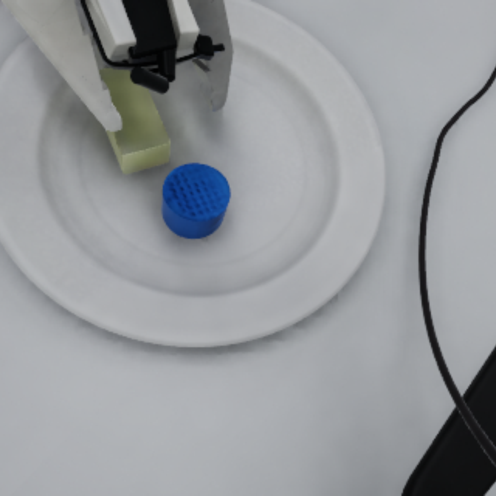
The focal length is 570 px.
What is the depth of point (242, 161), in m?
0.263
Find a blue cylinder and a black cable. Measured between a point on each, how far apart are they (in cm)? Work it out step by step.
Blue cylinder: at (203, 185), depth ≈ 23.0 cm
Black cable: at (473, 428), depth ≈ 16.4 cm
Offset in the image plane ≈ 12.0 cm
Depth offset = 23.0 − 16.4 = 6.6 cm
Straight-line distance = √(offset in the image plane² + depth offset²) = √(12.0² + 6.6²) = 13.7 cm
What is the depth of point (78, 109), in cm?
25.0
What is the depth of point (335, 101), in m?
0.277
